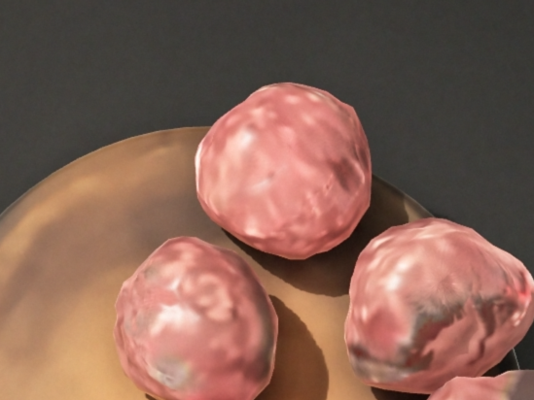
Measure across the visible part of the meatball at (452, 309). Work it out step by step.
Physical span ≈ 7.0 cm
Edge pixels: (350, 294), (533, 321)
Span in the image = √((533 − 350)² + (321 − 294)²) = 185 px
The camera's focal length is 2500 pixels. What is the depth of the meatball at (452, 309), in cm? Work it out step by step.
Distance from the camera = focal length × physical span ÷ span in the image = 2500 × 7.0 ÷ 185 = 94.6 cm
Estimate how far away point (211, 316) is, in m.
0.896
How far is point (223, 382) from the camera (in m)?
0.901
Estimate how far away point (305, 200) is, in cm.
91.8
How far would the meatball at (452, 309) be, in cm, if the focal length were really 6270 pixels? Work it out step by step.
Distance from the camera = focal length × physical span ÷ span in the image = 6270 × 7.0 ÷ 185 = 237.2 cm
